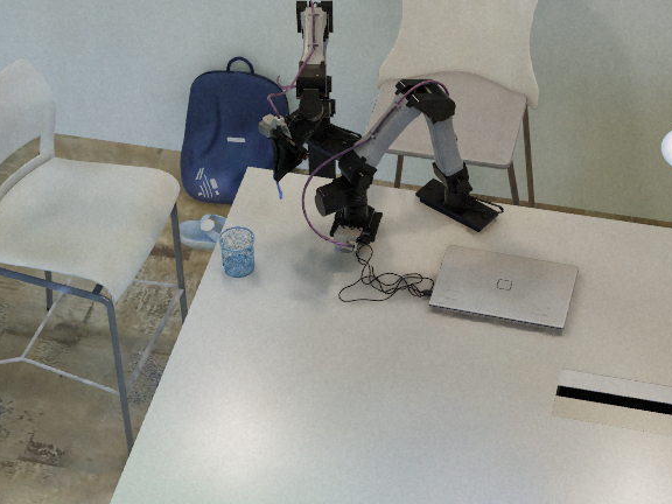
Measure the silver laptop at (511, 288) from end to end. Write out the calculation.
Actual size ≈ 32.5 cm
Edges: (438, 275), (571, 299)
Size in the image = sqrt((571 - 438)^2 + (299 - 275)^2) = 135 px
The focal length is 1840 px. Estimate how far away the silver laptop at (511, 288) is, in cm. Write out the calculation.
Distance from the camera = focal length * actual size / size in the image = 1840 * 32.5 / 135 = 443.0 cm
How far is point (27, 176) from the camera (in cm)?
538.2
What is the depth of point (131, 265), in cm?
510.2
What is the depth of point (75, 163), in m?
5.403
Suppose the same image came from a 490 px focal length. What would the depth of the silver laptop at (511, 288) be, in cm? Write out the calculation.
Distance from the camera = focal length * actual size / size in the image = 490 * 32.5 / 135 = 118.0 cm
